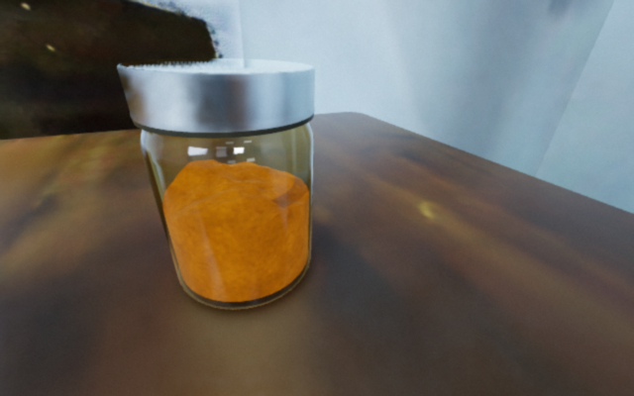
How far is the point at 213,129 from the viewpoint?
0.099m

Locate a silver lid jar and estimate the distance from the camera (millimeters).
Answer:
(259, 207), 119 millimeters

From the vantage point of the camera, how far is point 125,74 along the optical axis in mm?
98

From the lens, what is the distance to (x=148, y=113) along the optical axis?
0.329 feet

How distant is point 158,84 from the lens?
9.3cm

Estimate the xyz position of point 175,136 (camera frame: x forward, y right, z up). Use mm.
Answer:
(101, -51, 22)

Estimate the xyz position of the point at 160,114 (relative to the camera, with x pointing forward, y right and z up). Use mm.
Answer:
(98, -55, 29)

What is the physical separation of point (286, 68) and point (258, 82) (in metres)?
0.018

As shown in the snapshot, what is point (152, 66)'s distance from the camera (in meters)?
0.098

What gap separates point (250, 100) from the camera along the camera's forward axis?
0.098 metres

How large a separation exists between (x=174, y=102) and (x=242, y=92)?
2.3 centimetres

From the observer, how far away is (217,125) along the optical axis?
0.098 m

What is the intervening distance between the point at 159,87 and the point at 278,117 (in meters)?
0.041

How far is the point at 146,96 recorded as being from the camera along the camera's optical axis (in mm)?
97
